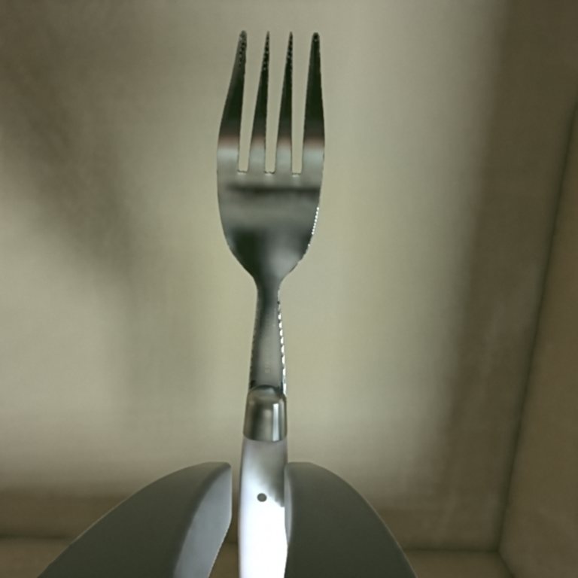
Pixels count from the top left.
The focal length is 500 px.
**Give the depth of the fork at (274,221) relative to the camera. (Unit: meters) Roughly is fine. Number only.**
0.12

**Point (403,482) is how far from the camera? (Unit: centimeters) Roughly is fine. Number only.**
27

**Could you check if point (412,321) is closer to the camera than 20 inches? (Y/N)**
Y

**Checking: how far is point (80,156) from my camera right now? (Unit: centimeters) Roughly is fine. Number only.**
23

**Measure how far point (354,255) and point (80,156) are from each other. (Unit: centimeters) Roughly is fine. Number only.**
13

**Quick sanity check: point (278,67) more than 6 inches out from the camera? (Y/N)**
Y

